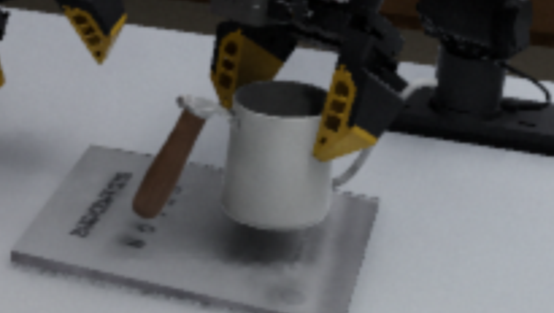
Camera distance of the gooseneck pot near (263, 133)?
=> Roughly 26.1 inches.
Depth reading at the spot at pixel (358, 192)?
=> Somewhere near 32.8 inches.
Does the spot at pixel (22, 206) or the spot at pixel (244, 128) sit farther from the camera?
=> The spot at pixel (22, 206) lies farther out.
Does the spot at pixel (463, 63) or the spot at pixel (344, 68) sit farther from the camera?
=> the spot at pixel (463, 63)
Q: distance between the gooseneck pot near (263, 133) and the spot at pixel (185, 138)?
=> Approximately 2.0 inches.
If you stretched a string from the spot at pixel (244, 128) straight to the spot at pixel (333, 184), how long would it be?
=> It comes to 3.7 inches.
